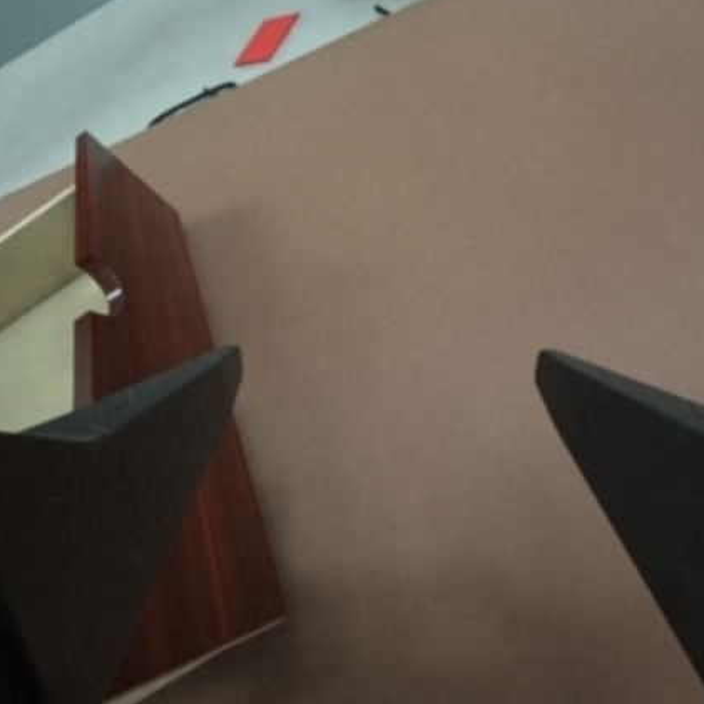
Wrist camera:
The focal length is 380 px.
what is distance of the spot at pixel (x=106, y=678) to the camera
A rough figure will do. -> Around 0.07 metres.
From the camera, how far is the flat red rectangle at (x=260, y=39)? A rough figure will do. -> Around 0.46 metres.
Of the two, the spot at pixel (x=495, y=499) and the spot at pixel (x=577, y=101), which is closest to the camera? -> The spot at pixel (x=495, y=499).
